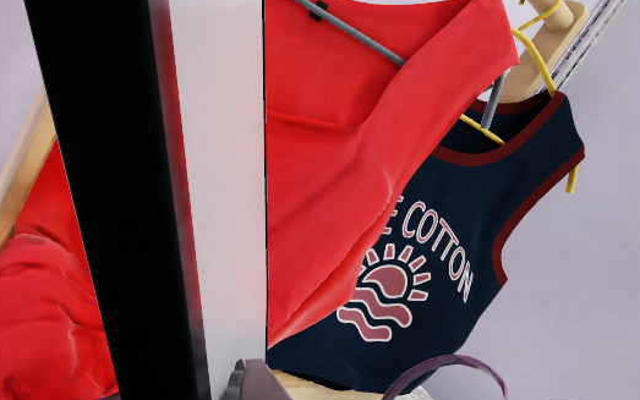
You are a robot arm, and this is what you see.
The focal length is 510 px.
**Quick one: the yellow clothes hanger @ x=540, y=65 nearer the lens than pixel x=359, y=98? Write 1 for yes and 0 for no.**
0

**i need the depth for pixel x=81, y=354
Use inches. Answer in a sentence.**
Pixel x=81, y=354 is at a depth of 15.8 inches.

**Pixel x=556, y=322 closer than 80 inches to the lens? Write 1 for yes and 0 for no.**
1

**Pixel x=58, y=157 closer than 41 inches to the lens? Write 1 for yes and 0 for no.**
1

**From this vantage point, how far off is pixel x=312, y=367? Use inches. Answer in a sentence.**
The estimated depth of pixel x=312, y=367 from the camera is 23.2 inches.

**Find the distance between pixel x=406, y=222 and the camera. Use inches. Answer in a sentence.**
Along the camera's viewing axis, pixel x=406, y=222 is 25.9 inches out.

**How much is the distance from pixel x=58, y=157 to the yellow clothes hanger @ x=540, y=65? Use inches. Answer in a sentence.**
The 3D distance between pixel x=58, y=157 and the yellow clothes hanger @ x=540, y=65 comes to 22.3 inches.

